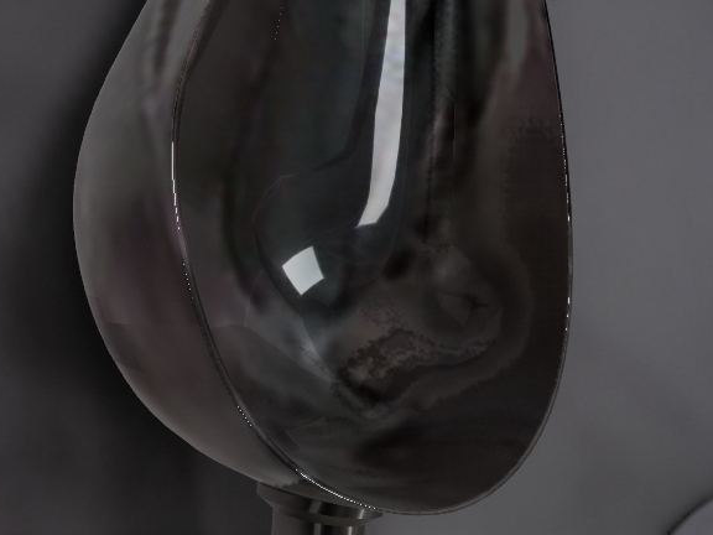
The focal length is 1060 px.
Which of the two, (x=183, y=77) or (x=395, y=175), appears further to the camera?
(x=395, y=175)

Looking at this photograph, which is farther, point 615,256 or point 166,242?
point 615,256

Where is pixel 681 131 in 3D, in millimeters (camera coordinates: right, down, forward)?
(99, -41, 323)

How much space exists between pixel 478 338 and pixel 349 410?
0.095 ft

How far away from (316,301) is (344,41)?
0.179ft

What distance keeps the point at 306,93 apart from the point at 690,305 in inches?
6.39

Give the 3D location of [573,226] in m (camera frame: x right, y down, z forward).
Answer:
(0.057, -0.011, 0.278)

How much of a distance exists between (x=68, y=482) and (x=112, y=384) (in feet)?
0.056

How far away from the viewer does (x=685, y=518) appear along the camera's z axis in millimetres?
310

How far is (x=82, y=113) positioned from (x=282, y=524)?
0.075 meters

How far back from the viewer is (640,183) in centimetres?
30.4

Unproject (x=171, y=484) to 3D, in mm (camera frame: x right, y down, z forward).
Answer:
(-32, 37, 183)

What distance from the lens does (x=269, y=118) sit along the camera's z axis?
20.3 centimetres

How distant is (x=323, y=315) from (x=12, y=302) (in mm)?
64

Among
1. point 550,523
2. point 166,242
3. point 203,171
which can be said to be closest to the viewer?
point 166,242

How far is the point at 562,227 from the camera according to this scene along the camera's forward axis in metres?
0.204

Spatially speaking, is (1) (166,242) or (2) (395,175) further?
(2) (395,175)

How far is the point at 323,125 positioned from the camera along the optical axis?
0.213 meters

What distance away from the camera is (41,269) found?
16.8cm

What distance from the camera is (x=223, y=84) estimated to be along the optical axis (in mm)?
196

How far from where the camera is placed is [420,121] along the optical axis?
0.224 meters

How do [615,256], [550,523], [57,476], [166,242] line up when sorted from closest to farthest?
[166,242] < [57,476] < [550,523] < [615,256]

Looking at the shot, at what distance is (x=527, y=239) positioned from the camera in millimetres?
209
